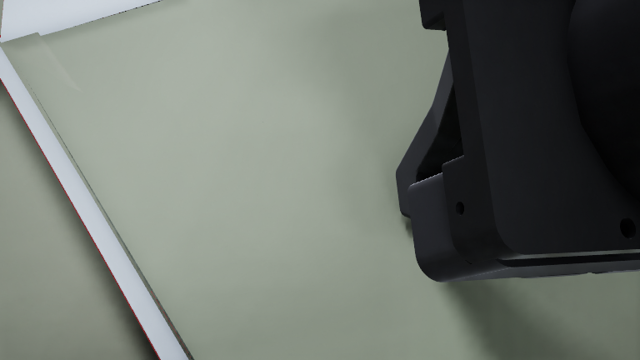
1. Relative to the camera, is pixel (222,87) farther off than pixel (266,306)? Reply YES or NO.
YES
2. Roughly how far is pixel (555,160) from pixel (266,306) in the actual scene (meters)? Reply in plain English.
Pixel (266,306) lies at a distance from pixel (555,160) of about 0.104 meters.
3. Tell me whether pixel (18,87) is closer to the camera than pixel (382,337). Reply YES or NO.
NO
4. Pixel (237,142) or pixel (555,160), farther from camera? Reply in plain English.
Seen from the camera, of pixel (237,142) and pixel (555,160) the further one is pixel (237,142).
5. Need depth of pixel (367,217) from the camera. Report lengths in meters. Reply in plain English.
The distance between the lens and pixel (367,217) is 0.264 meters.
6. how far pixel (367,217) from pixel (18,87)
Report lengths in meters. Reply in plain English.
The distance of pixel (367,217) from pixel (18,87) is about 0.118 meters.
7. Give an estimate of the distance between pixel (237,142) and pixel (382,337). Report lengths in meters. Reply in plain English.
A straight line from pixel (237,142) to pixel (382,337) would be 0.082 meters long.
